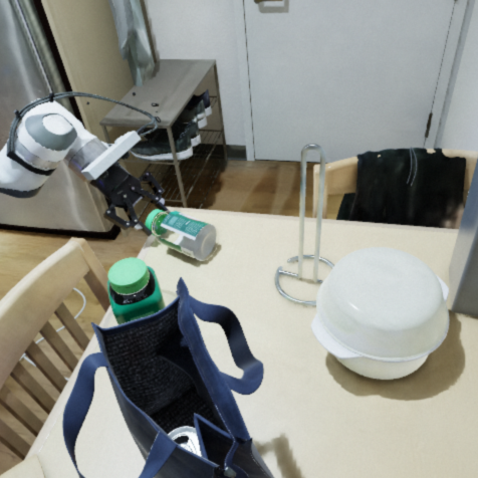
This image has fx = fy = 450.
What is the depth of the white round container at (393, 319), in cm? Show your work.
Real span ~ 19.2 cm
Edge pixels: (316, 303), (445, 303)
Span in pixels = 445 - 316 = 129 px
Distance from the camera = focal length * real span / span in pixels = 450 * 19.2 / 129 = 67.0 cm
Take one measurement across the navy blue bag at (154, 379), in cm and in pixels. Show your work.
Real span ~ 20.1 cm
Edge pixels: (76, 379), (262, 379)
Span in pixels = 262 - 76 = 186 px
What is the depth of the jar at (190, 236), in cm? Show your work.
Real span ~ 15.2 cm
Edge pixels: (152, 221), (216, 247)
Span in pixels = sqrt((216 - 152)**2 + (247 - 221)**2) = 69 px
Distance from the camera = focal length * real span / span in pixels = 450 * 15.2 / 69 = 99.1 cm
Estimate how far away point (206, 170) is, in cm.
266.1
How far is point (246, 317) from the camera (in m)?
0.83
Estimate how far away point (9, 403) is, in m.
0.76
